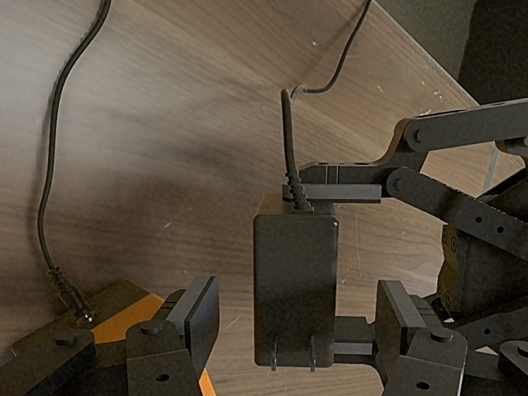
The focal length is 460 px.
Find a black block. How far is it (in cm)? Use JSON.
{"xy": [309, 316], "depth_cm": 16.0}
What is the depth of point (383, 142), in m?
0.43
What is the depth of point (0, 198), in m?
0.23
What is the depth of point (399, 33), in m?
0.42
